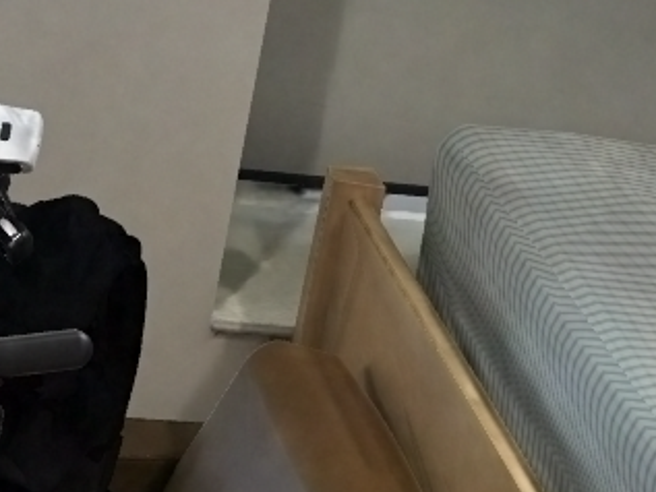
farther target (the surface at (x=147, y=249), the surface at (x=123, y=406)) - the surface at (x=147, y=249)
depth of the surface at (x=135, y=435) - 3.1m
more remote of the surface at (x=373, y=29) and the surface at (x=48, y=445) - the surface at (x=373, y=29)
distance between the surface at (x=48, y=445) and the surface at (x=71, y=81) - 0.7m
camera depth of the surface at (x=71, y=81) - 3.1m
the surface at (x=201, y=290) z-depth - 3.3m
